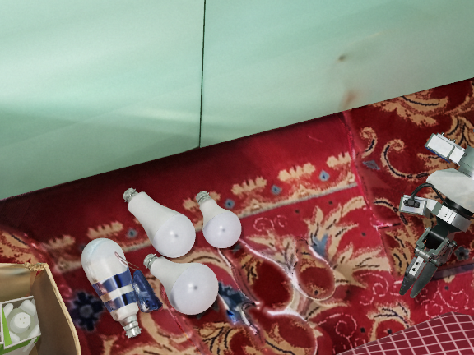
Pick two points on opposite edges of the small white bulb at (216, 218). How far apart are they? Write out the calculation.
Actual size ≈ 5.2 cm
Edges: (203, 221), (236, 215)
Size in the image = √((236 - 203)² + (221 - 215)²) = 34 px
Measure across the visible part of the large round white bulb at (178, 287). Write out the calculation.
Actual size ≈ 7.1 cm
Edges: (174, 308), (183, 263)
Size in the image = √((183 - 174)² + (308 - 263)²) = 46 px
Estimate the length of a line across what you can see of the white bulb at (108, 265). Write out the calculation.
Actual size ≈ 13.0 cm
Edges: (92, 240), (138, 311)
Size in the image = √((138 - 92)² + (311 - 240)²) = 85 px
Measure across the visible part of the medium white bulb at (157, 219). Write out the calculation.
Actual size ≈ 14.5 cm
Edges: (127, 189), (189, 251)
Size in the image = √((189 - 127)² + (251 - 189)²) = 88 px
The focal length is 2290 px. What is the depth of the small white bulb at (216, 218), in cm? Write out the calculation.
Depth = focal length · actual size / size in the image = 2290 · 5.2 / 34 = 350.2 cm
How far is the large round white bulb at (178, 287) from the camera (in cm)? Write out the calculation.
Depth = focal length · actual size / size in the image = 2290 · 7.1 / 46 = 353.5 cm
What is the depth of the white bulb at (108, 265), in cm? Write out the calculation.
Depth = focal length · actual size / size in the image = 2290 · 13.0 / 85 = 350.2 cm
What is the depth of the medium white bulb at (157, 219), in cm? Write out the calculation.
Depth = focal length · actual size / size in the image = 2290 · 14.5 / 88 = 377.3 cm
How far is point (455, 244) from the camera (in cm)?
349.0
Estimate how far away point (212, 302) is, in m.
3.504
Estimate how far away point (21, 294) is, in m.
3.444
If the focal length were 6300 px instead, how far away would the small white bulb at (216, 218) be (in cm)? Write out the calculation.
Depth = focal length · actual size / size in the image = 6300 · 5.2 / 34 = 963.5 cm
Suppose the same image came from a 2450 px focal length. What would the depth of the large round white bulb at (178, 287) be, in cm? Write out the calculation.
Depth = focal length · actual size / size in the image = 2450 · 7.1 / 46 = 378.2 cm
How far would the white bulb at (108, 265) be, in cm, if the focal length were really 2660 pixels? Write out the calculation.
Depth = focal length · actual size / size in the image = 2660 · 13.0 / 85 = 406.8 cm
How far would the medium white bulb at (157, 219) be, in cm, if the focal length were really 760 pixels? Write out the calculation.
Depth = focal length · actual size / size in the image = 760 · 14.5 / 88 = 125.2 cm
